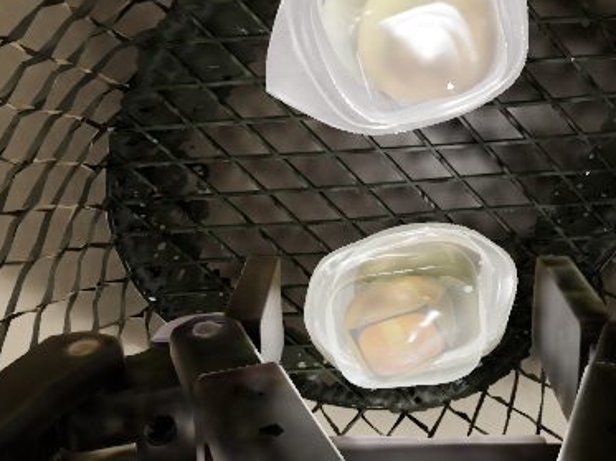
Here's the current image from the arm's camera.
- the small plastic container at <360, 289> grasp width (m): 0.046
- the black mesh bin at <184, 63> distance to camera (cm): 15.1
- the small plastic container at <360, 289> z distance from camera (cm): 14.6
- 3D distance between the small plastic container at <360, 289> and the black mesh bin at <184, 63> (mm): 59
